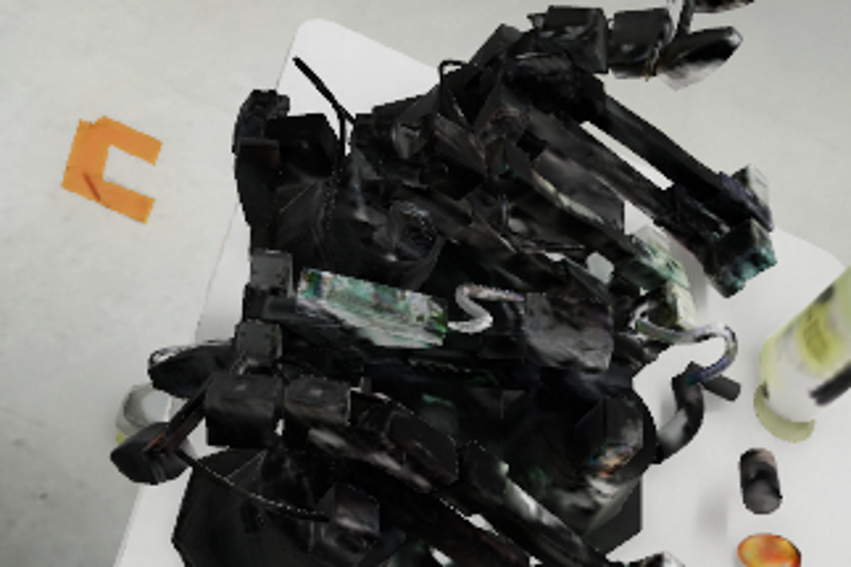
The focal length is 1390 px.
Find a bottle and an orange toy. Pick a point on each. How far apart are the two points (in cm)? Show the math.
Bottle: pixel (831, 365), depth ≈ 115.1 cm
Orange toy: pixel (778, 555), depth ≈ 107.1 cm
Gap across the image ≈ 15.9 cm
Depth gap = 115.1 - 107.1 = 8.0 cm
Straight-line distance = sqrt(gap across the image^2 + depth gap^2) = sqrt(15.9^2 + 8.0^2) = 17.8 cm
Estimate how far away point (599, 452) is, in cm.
95.0
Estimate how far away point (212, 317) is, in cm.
100.7
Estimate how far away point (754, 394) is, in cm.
120.8
